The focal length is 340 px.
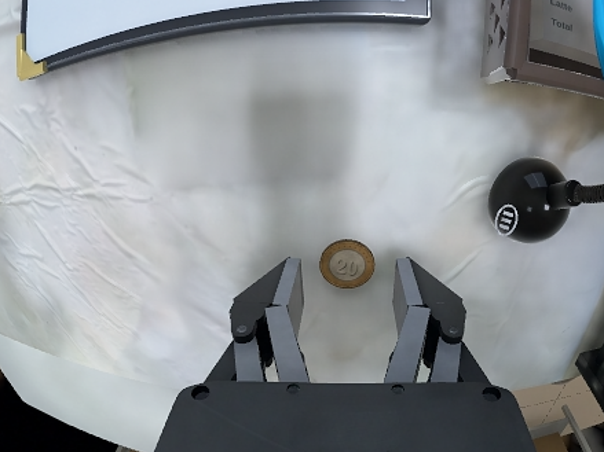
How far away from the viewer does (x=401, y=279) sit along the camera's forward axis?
0.14 meters

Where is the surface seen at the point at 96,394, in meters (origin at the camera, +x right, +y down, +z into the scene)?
(-0.534, 0.427, 0.684)

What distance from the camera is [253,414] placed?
0.218 ft

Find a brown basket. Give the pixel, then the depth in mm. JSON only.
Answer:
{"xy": [541, 69], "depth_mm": 68}

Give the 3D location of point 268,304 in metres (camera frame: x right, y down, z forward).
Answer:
(-0.013, 0.030, 0.127)

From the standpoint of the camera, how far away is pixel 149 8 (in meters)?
0.13

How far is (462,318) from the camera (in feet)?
0.35

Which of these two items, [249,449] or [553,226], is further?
[553,226]

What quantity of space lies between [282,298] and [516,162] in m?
0.13

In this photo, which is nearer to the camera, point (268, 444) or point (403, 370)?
point (268, 444)

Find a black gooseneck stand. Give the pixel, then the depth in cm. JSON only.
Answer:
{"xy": [531, 204], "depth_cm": 12.6}

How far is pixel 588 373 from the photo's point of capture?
0.17m

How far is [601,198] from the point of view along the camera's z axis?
0.299 ft

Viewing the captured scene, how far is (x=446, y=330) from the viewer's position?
0.341ft

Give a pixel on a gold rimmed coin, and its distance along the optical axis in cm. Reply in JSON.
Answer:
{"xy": [358, 258], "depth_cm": 17.6}

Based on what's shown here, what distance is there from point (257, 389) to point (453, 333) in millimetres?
67

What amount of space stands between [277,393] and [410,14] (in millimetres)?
145

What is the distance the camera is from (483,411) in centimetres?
5.9

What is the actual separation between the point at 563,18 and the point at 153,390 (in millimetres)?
805

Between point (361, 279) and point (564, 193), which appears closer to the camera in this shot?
point (564, 193)
